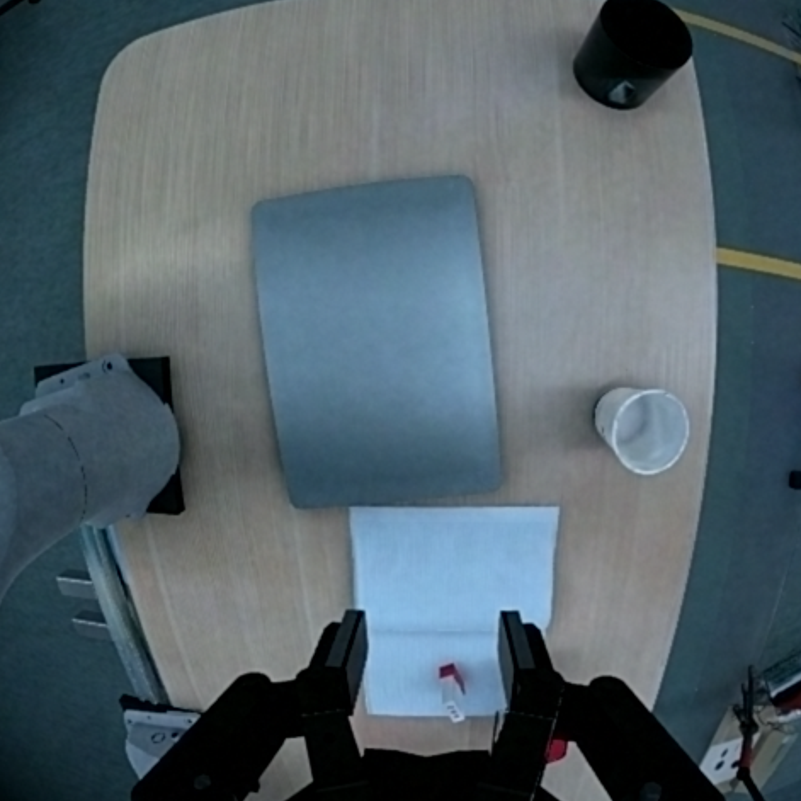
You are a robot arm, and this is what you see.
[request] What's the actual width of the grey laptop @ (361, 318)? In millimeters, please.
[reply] 211 mm
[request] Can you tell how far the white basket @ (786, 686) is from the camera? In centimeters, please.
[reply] 129 cm
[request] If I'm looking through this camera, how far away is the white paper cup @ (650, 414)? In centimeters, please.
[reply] 44 cm
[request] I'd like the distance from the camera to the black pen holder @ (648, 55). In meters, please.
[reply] 0.35 m
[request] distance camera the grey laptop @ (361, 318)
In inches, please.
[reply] 17 in
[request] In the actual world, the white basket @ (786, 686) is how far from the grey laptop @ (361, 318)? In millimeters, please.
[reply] 1929 mm
